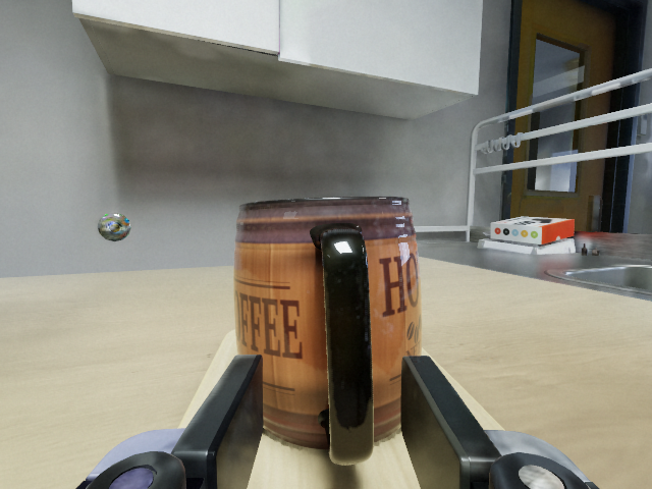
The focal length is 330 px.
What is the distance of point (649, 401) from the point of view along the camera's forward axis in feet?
0.639

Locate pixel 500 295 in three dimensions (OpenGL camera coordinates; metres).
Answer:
(0.233, -0.069, -0.446)

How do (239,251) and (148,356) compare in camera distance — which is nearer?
(239,251)

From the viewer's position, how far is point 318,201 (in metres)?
0.128

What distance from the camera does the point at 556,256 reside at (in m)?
0.921

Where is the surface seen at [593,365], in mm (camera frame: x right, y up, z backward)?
(194, -87, -242)

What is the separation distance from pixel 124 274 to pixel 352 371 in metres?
0.612

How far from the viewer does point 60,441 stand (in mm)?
160

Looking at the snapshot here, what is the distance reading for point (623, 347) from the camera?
0.897 ft

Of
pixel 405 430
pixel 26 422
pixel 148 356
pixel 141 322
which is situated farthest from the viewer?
pixel 141 322

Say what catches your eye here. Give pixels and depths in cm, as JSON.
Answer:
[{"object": "cup", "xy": [343, 277], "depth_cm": 10.0}]

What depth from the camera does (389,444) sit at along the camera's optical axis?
0.143m

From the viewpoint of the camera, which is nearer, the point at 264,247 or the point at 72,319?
the point at 264,247

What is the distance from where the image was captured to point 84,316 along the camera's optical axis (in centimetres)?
35.3

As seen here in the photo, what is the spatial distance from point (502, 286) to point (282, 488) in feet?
1.556

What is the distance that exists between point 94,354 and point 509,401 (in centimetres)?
29.4

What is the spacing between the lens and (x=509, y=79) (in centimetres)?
145.2

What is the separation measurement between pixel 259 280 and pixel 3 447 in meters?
0.148
